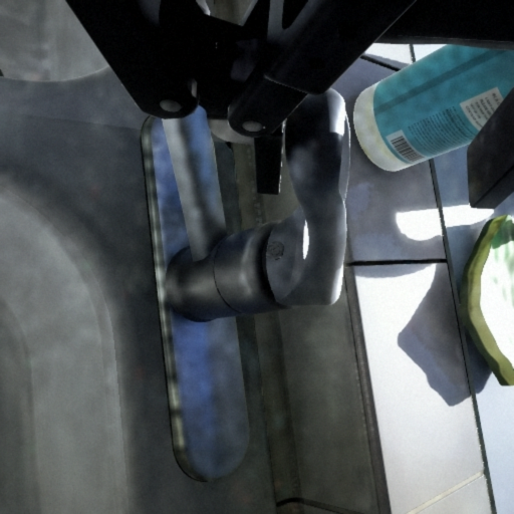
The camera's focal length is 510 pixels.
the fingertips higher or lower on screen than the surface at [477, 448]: higher
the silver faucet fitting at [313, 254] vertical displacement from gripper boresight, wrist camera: down: 1.7 cm
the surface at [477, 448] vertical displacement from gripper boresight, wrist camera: down: 9.6 cm
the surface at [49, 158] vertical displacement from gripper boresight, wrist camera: up: 7.3 cm
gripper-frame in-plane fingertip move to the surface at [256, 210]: left: 4.0 cm and up: 7.7 cm
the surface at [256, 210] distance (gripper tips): 22.9 cm
